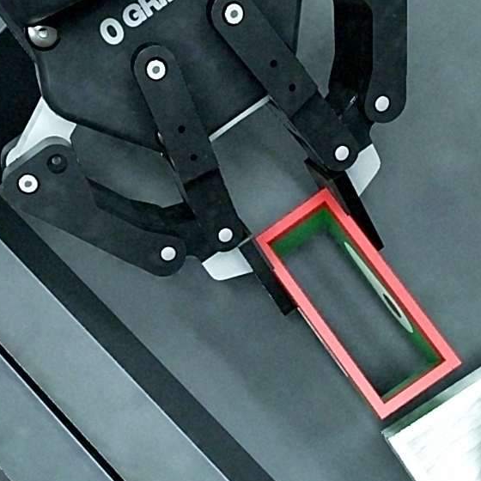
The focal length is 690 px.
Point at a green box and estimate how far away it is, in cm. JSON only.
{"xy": [356, 244], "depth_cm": 23.5}
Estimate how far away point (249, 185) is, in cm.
29.6
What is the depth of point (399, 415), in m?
0.278
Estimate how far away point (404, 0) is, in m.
0.201
